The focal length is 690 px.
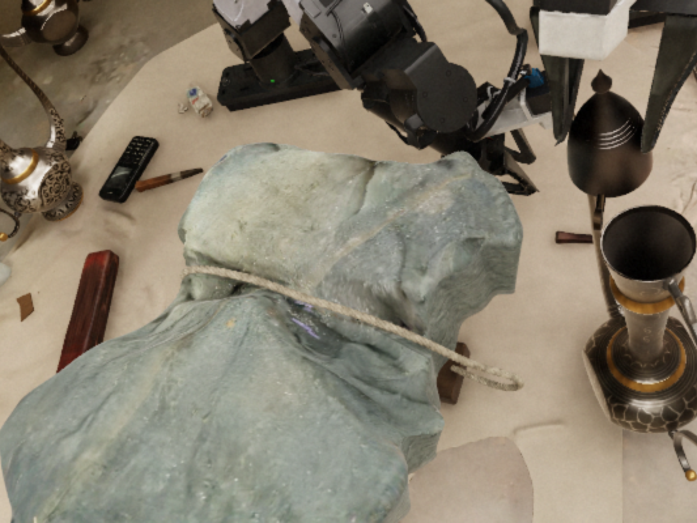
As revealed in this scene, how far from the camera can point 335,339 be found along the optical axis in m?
0.514

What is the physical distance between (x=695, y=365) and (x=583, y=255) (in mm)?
198

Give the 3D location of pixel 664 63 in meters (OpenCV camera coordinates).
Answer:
(0.158, -0.099, 0.342)

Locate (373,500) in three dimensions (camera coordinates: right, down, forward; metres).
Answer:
(0.014, 0.135, 0.391)

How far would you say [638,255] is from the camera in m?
0.462

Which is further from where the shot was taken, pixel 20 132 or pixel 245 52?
pixel 20 132

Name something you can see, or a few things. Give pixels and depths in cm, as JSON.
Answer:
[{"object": "ornate silver ewer", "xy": [22, 183], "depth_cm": 97.4}, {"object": "dark pointed metal cup", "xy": [599, 149], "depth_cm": 38.4}, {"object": "beige rope", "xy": [391, 327], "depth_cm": 50.5}, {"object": "reddish-brown wooden block", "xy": [89, 334], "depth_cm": 87.7}]

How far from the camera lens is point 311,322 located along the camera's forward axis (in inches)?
20.31

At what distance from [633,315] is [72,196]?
0.838 m

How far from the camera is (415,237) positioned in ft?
1.618

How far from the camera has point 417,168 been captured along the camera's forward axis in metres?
0.530

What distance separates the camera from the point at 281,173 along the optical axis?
568mm

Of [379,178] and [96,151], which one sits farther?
[96,151]

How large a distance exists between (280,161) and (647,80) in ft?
1.607

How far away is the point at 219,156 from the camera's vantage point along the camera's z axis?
0.999 metres

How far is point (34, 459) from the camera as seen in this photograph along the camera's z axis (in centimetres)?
45.8

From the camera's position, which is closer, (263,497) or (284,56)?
(263,497)

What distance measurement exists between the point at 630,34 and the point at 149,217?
2.238 feet
